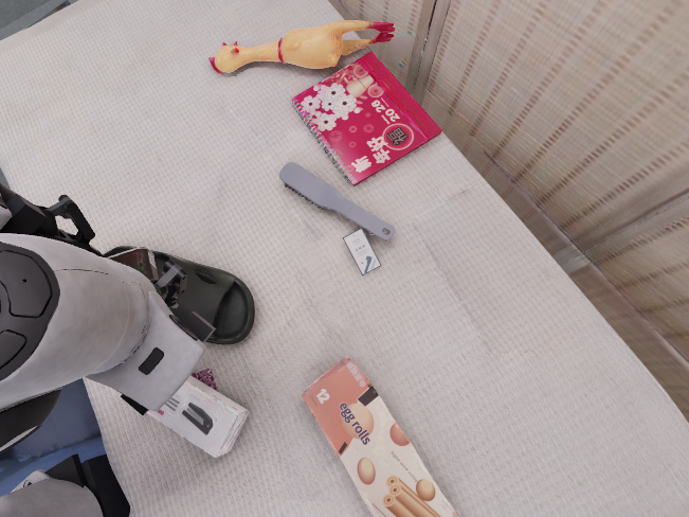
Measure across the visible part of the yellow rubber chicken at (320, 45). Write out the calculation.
Physical size ≈ 33.5 cm
Opposite edges: (212, 67), (391, 32)
Apparent size = sqrt((391 - 212)^2 + (67 - 32)^2) = 182 px
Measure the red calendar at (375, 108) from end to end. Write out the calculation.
Physical size ≈ 18.2 cm
Opposite edges: (322, 146), (405, 88)
Apparent size = sqrt((405 - 322)^2 + (146 - 88)^2) = 101 px
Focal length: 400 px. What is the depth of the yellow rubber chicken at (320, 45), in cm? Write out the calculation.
Depth = focal length * physical size / apparent size = 400 * 33.5 / 182 = 73.6 cm
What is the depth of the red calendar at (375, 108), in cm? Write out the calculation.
Depth = focal length * physical size / apparent size = 400 * 18.2 / 101 = 72.1 cm
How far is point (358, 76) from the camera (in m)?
0.724
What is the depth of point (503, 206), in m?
0.631
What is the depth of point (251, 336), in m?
0.618
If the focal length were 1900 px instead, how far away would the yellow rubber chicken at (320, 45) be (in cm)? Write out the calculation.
Depth = focal length * physical size / apparent size = 1900 * 33.5 / 182 = 349.7 cm
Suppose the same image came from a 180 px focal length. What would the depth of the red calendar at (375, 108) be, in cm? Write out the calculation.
Depth = focal length * physical size / apparent size = 180 * 18.2 / 101 = 32.4 cm
